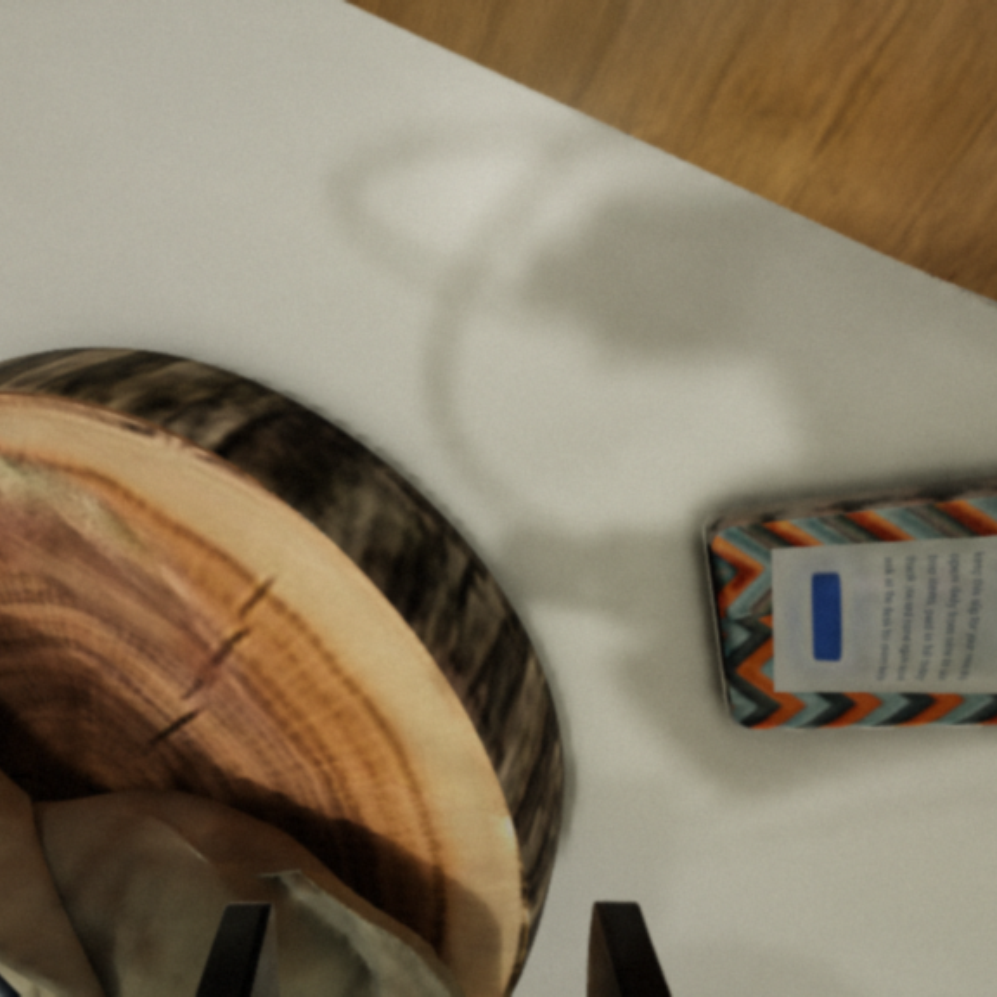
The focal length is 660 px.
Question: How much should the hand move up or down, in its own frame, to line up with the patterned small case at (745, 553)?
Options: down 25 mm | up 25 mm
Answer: up 25 mm

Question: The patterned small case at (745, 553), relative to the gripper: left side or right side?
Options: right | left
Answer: right

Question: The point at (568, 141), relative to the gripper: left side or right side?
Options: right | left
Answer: right

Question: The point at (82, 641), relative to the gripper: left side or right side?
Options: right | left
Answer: left

